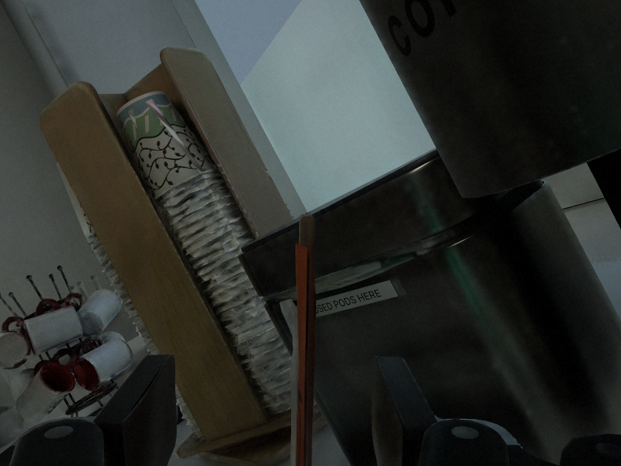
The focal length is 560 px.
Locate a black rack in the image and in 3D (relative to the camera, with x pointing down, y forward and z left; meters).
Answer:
(78, 403), at (0.457, 1.483, 0.623)

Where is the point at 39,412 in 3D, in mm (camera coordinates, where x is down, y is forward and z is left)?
(413, 1273, 627)

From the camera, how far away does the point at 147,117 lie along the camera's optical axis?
0.608 metres

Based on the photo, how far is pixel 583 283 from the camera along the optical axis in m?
0.338

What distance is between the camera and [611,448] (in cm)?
7.7

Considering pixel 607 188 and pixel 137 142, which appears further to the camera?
pixel 137 142

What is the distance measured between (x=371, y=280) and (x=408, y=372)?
0.800ft

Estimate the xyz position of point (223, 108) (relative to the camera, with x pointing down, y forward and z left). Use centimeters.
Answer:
(-15.2, 67.8, 10.7)

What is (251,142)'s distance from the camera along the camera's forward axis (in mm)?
701

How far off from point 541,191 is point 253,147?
0.427m

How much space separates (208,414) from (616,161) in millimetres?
532

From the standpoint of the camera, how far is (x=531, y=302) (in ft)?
1.012

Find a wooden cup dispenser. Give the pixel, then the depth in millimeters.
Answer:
[160, 302], 629 millimeters

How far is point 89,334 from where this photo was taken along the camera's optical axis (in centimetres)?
145.4

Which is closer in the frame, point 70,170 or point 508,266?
point 508,266

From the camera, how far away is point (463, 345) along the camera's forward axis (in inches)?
12.87

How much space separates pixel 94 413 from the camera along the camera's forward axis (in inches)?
60.02

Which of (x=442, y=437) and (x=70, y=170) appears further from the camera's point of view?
(x=70, y=170)

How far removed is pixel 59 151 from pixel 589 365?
572 millimetres
